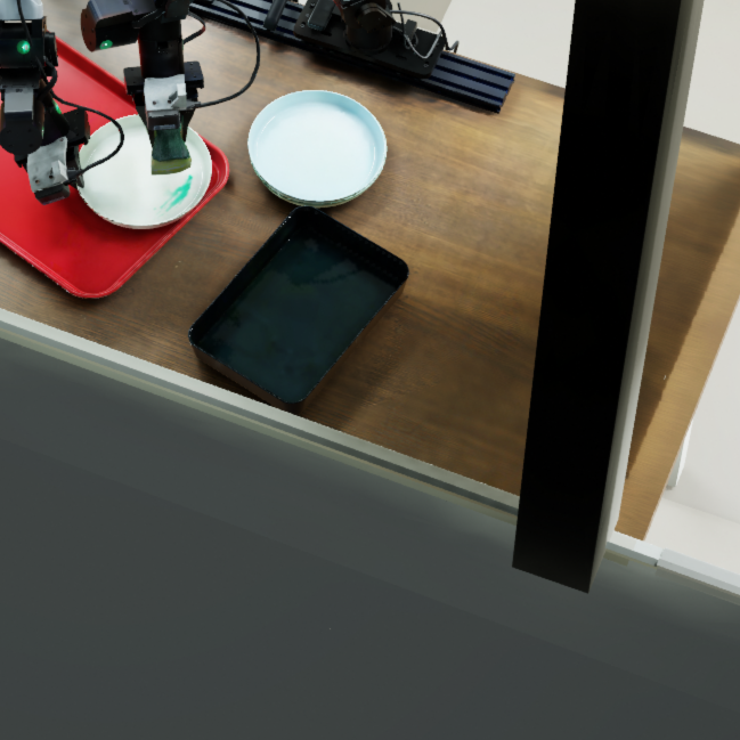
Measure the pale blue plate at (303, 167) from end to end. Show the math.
Real size ≈ 18.3 cm
Endpoints: (248, 147), (385, 147)
Size in the image = 385 − 248 = 137 px
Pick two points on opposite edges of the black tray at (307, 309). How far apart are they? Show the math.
Real size ≈ 18.7 cm
Endpoints: (246, 263), (352, 352)
Size in the image = √((352 − 246)² + (352 − 263)²) = 138 px
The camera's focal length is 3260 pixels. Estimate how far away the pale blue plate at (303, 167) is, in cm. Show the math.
Depth = focal length × real size / size in the image = 3260 × 18.3 / 137 = 435.5 cm
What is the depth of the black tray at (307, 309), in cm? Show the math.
Depth = focal length × real size / size in the image = 3260 × 18.7 / 138 = 441.8 cm
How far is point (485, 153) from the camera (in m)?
4.38
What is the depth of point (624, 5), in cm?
275.5
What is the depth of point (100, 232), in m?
4.34
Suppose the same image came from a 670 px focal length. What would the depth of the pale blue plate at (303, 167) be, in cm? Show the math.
Depth = focal length × real size / size in the image = 670 × 18.3 / 137 = 89.5 cm
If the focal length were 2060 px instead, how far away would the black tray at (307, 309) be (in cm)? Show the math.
Depth = focal length × real size / size in the image = 2060 × 18.7 / 138 = 279.1 cm
